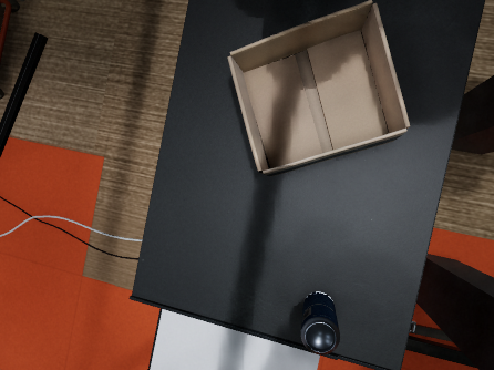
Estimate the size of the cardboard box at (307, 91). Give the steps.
Physical size ≈ 22.4 cm
Edges: (241, 111), (394, 67)
Size in pixels = √((394 − 241)² + (111 − 67)²) = 159 px
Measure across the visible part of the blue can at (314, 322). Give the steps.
Physical size ≈ 4.9 cm
Edges: (301, 322), (337, 322)
Size in pixels = 337 − 301 = 36 px
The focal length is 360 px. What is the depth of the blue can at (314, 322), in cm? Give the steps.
Depth = focal length × physical size / size in pixels = 360 × 4.9 / 36 = 49.0 cm
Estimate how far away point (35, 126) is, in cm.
152.4
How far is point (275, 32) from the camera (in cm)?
62.7
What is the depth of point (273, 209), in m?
0.629
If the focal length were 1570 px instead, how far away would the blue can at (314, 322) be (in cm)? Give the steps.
Depth = focal length × physical size / size in pixels = 1570 × 4.9 / 36 = 213.7 cm
